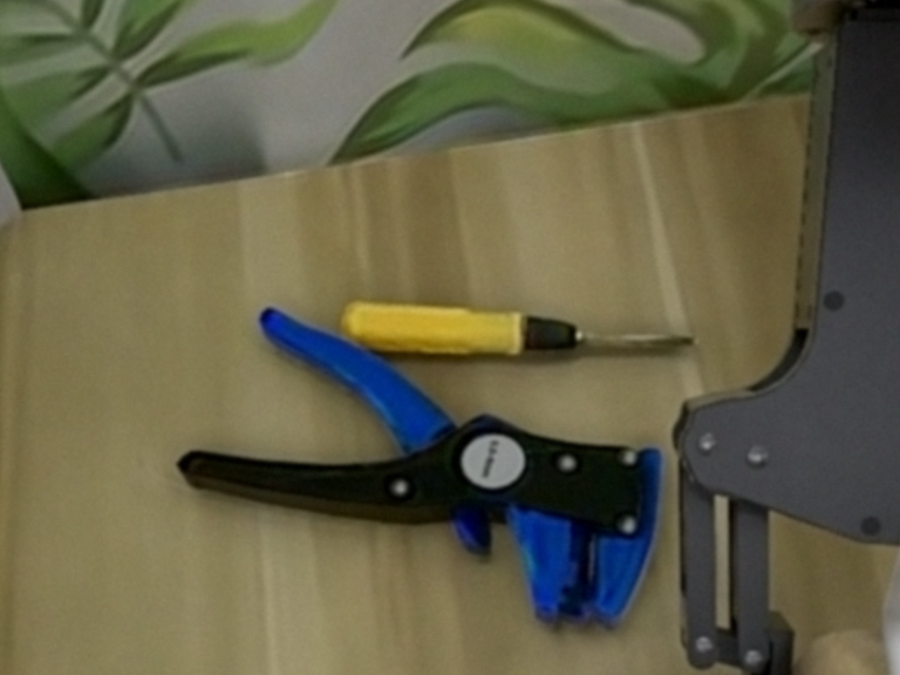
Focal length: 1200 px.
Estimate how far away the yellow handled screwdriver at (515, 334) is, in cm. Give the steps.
Physical span: about 12.8 cm
Edges: (342, 324), (678, 345)
Span in the image = sqrt((678 - 342)^2 + (345 - 324)^2) = 337 px
Depth = focal length * physical span / span in the image = 1200 * 12.8 / 337 = 45.6 cm
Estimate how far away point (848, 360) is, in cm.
22.6
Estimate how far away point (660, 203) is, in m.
0.49
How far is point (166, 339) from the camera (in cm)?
48.6
